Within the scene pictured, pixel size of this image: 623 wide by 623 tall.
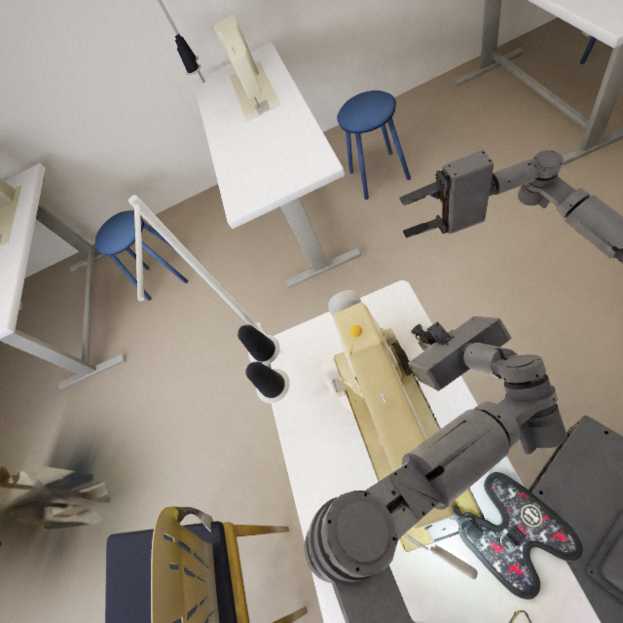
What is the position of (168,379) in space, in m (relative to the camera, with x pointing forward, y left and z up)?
(2.090, 0.782, -0.371)

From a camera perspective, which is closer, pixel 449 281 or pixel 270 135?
pixel 270 135

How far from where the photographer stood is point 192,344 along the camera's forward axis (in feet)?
7.08

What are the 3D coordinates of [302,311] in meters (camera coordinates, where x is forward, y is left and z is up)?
(2.038, 0.049, 0.003)

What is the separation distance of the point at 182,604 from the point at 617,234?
1276 mm

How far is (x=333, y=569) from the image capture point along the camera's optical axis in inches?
15.50

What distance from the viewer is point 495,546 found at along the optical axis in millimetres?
742

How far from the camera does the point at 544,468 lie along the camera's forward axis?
1.15 meters

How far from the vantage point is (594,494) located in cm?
98.3

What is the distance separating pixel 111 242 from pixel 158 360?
0.70 meters

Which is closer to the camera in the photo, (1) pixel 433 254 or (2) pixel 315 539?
(2) pixel 315 539

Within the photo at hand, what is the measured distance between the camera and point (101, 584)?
65.59 inches

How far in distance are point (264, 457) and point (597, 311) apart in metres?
1.55

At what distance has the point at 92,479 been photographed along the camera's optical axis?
1.93m

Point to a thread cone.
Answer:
(269, 379)

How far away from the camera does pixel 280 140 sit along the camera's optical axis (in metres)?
1.61

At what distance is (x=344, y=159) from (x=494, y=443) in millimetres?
2372

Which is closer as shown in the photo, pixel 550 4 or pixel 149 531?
pixel 149 531
